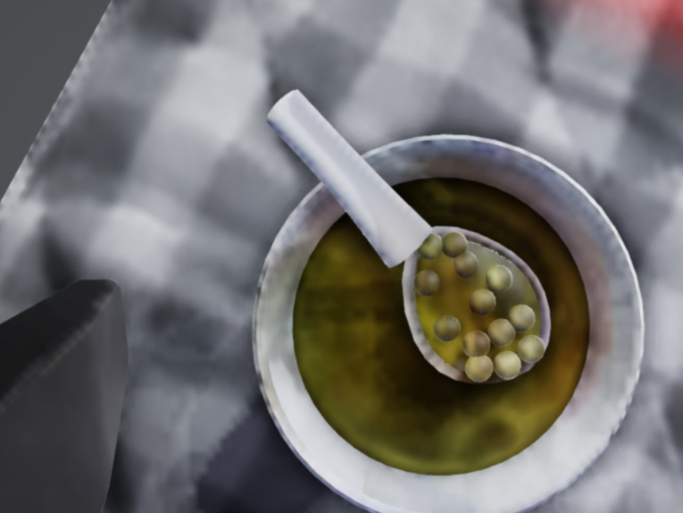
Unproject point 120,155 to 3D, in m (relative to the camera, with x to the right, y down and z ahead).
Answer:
(-0.027, -0.012, 0.132)

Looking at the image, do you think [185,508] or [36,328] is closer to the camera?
[36,328]

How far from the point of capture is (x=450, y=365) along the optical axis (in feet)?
0.373

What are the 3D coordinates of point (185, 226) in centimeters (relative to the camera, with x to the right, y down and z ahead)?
(-1.9, -0.4, 13.2)

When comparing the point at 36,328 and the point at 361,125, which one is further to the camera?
the point at 361,125

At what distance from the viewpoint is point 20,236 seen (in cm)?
13.2

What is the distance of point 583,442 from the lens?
0.113 meters

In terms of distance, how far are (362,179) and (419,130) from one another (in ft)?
0.090

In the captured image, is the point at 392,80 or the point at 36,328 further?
the point at 392,80

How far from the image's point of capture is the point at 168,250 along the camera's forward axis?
0.432ft

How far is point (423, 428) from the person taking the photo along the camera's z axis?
11.9 cm

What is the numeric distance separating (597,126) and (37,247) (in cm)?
7.1

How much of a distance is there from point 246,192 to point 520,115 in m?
0.035

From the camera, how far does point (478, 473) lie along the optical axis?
11.8cm

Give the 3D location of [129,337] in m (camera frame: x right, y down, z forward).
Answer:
(-0.026, 0.010, 0.132)

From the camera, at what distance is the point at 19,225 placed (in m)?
0.132

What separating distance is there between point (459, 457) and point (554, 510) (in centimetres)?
2.0

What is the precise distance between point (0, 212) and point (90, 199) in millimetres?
11

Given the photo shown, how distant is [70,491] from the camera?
0.093 meters

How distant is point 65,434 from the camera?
3.61 inches
